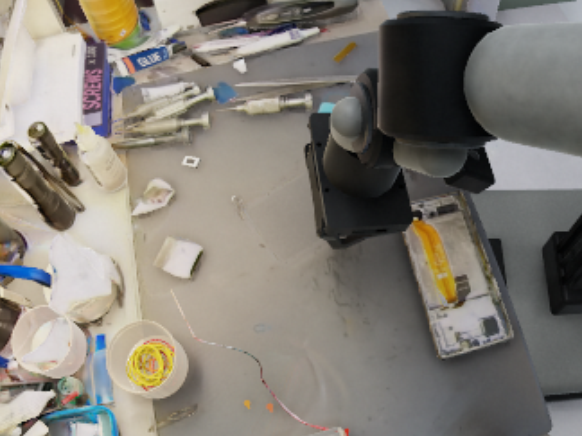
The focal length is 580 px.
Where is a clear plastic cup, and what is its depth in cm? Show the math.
Position in the image: (117, 348)
Opposite edges: (116, 332), (175, 391)
Size in the image = √((175 - 116)² + (391 - 332)²) = 83 px
True size ≈ 7.4 cm
Distance = focal length × true size / size in the image = 580 × 7.4 / 83 = 51.7 cm
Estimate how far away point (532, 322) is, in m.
1.100
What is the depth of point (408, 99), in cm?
25.4
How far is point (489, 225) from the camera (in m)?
1.210
